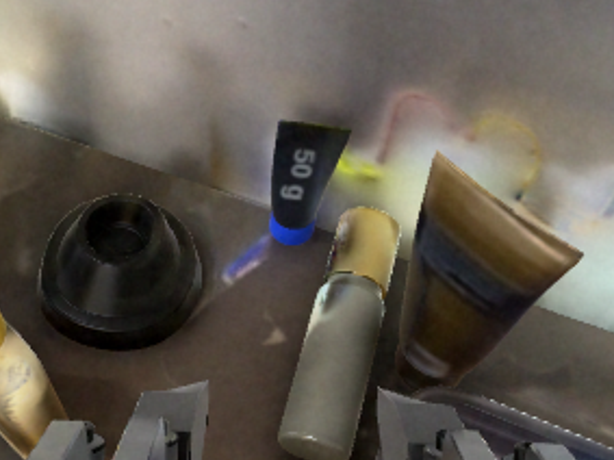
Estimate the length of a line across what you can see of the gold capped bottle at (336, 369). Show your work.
Actual size ≈ 3.1 cm
Opposite edges: (299, 360), (368, 377)
Apparent size = √((368 - 299)² + (377 - 360)²) = 71 px
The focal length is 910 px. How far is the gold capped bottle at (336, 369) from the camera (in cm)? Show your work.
Depth = focal length · actual size / apparent size = 910 · 3.1 / 71 = 39.7 cm
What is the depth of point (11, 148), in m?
0.490
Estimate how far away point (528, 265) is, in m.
0.315
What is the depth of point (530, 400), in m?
0.419
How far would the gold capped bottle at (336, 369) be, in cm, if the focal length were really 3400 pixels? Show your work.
Depth = focal length · actual size / apparent size = 3400 · 3.1 / 71 = 148.5 cm
